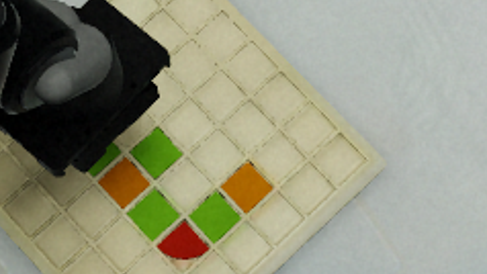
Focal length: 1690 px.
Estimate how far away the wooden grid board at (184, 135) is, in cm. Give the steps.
Physical span ≈ 21.8 cm
Endpoints: (38, 267), (278, 51)
Span in pixels = sqrt((278 - 38)^2 + (267 - 51)^2) = 323 px
Depth = focal length * physical span / span in pixels = 1690 * 21.8 / 323 = 114.1 cm
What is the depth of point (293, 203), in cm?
114.0
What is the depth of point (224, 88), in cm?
115.8
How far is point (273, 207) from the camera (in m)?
1.141
